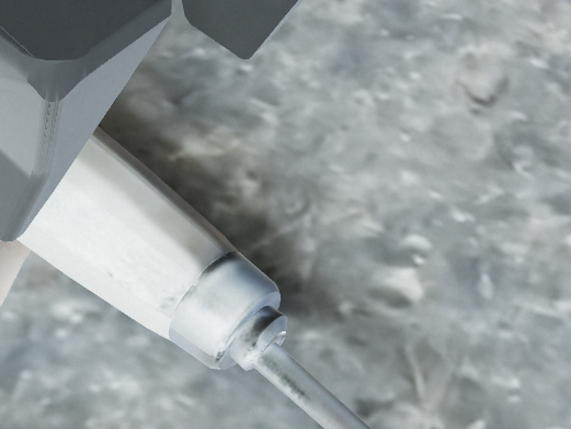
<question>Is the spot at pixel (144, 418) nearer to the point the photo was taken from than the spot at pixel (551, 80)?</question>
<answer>Yes.</answer>
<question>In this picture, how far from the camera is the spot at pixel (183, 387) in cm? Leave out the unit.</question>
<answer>30.2</answer>
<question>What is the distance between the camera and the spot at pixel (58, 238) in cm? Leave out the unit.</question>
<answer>29.4</answer>
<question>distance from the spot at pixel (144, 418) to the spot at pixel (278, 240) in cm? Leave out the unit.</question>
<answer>4.6</answer>
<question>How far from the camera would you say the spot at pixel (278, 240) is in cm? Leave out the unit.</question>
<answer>32.2</answer>
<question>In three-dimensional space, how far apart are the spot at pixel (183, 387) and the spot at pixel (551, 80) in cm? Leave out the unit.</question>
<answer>10.5</answer>
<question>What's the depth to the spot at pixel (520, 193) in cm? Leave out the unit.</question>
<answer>33.4</answer>
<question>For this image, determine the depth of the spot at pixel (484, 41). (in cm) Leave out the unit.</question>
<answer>35.7</answer>
